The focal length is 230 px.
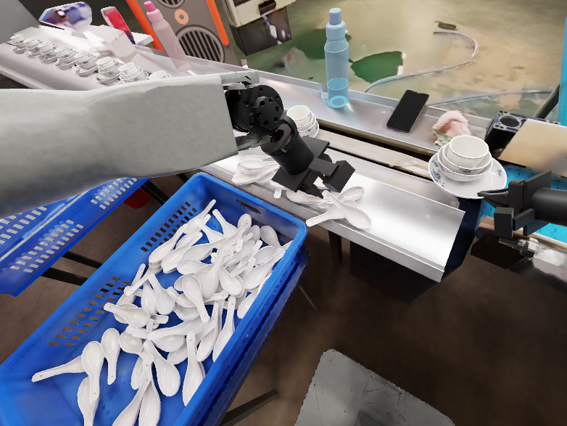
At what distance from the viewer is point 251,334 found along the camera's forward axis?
0.576 meters

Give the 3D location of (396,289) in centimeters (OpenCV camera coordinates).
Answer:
(55.7, 35.6, 108.9)

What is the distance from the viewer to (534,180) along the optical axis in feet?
1.093

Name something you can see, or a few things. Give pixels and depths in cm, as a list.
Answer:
- spoon (350, 215): 51.7 cm
- blue crate (87, 214): 83.1 cm

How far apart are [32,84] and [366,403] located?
7.030 feet

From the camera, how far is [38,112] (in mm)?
204

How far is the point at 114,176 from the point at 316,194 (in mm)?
280

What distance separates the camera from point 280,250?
24.09 inches

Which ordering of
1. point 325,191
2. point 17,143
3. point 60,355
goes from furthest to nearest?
1. point 60,355
2. point 325,191
3. point 17,143

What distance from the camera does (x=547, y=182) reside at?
0.343m

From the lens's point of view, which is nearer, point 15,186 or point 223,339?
point 15,186

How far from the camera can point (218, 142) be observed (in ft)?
0.889

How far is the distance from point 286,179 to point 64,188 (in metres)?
0.258

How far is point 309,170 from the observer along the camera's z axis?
0.370 meters

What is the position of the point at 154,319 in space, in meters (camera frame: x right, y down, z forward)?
(-0.302, 0.251, 0.636)

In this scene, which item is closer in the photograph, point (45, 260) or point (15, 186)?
point (15, 186)

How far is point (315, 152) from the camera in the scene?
37.9cm

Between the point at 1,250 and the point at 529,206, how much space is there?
1213mm
